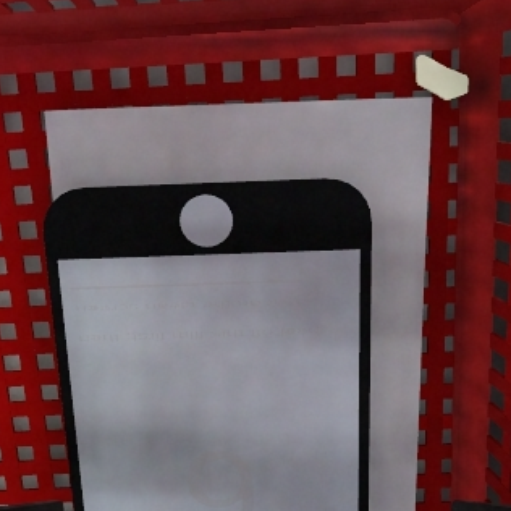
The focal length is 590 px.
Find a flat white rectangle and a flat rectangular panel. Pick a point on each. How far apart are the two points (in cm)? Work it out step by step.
Flat white rectangle: pixel (364, 139), depth ≈ 12.5 cm
Flat rectangular panel: pixel (160, 320), depth ≈ 13.2 cm
Difference in the image plane ≈ 5.9 cm
Depth difference = 13.2 - 12.5 = 0.7 cm
Distance = √(difference in the image plane² + depth difference²) = √(5.9² + 0.7²) = 5.9 cm
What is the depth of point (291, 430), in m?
0.138
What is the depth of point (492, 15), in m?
0.114
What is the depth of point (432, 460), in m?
0.146
